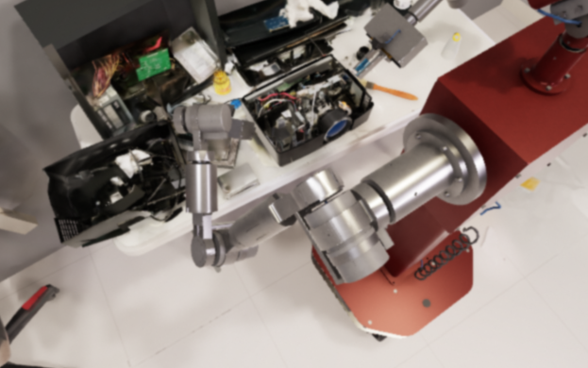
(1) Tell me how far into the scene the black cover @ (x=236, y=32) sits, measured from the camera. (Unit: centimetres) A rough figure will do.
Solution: Approximately 119 cm.
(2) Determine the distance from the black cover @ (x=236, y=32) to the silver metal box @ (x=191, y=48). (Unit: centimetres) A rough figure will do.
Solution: Approximately 15 cm.
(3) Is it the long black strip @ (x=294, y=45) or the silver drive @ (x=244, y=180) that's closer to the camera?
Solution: The silver drive.
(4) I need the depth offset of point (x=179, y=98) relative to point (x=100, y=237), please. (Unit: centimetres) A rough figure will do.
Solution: Approximately 20 cm.
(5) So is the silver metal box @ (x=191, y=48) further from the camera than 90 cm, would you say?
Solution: Yes.
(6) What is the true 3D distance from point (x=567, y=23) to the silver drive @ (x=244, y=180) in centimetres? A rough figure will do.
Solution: Approximately 77 cm.
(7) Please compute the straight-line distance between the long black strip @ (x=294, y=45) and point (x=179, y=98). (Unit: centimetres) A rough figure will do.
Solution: Approximately 40 cm.
